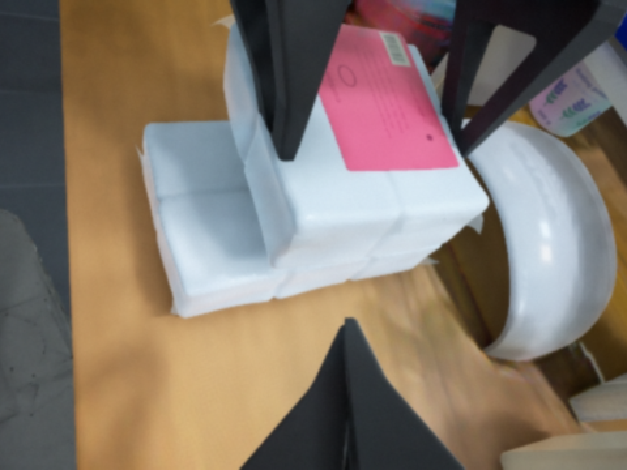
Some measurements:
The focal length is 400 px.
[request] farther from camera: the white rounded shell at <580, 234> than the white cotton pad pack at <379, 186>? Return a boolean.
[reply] True
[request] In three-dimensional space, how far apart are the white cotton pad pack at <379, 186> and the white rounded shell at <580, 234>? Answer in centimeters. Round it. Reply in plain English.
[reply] Best guess: 16 cm.
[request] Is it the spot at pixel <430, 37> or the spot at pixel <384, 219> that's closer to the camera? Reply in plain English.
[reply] I'd say the spot at pixel <384, 219>.
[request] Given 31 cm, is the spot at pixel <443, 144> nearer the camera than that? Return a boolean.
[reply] True
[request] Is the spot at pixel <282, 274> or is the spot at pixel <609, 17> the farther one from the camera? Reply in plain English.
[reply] The more distant is the spot at pixel <282, 274>.
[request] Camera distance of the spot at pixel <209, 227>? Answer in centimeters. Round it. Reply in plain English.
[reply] Maybe 19 cm.
